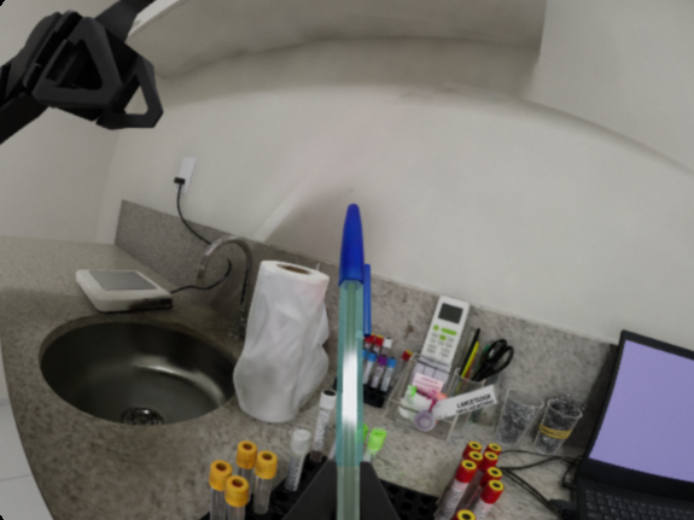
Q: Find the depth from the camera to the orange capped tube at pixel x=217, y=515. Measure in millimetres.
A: 158 mm
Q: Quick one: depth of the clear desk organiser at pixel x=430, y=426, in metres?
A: 0.396 m
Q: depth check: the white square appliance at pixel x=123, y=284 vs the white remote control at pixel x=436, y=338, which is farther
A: the white square appliance
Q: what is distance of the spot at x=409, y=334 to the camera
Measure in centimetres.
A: 51.8 cm
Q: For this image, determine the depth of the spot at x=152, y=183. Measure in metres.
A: 0.941 m
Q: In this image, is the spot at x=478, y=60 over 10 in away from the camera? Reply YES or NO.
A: YES
